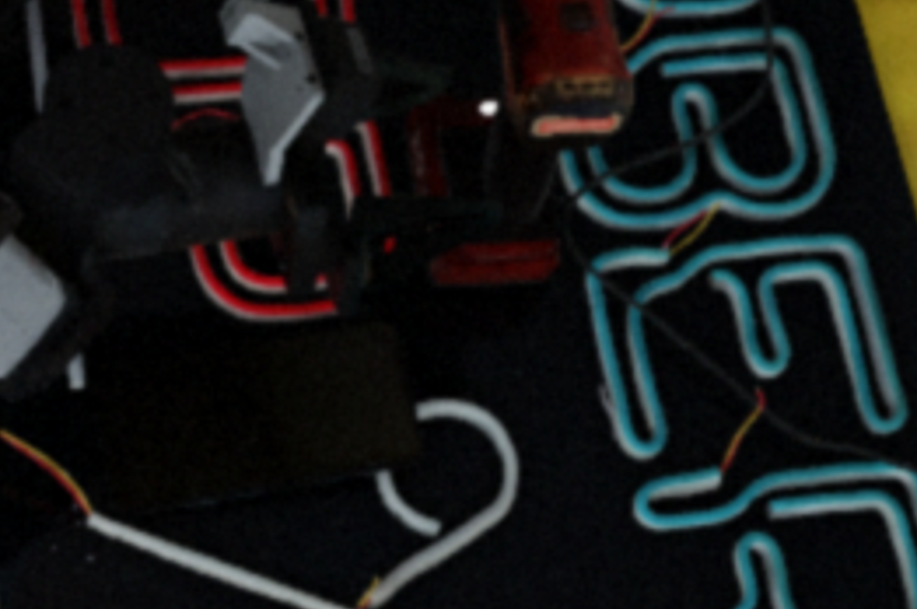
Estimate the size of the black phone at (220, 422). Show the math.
True size ≈ 16.2 cm
Edges: (98, 444), (412, 388)
Apparent size = √((412 - 98)² + (444 - 388)²) = 319 px
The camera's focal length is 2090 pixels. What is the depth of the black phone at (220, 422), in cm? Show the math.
Distance from the camera = focal length × true size / apparent size = 2090 × 16.2 / 319 = 106.1 cm
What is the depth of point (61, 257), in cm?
93.8
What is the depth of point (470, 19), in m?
1.169
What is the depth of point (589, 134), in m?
0.930
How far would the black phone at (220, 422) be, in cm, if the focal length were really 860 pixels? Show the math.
Distance from the camera = focal length × true size / apparent size = 860 × 16.2 / 319 = 43.7 cm
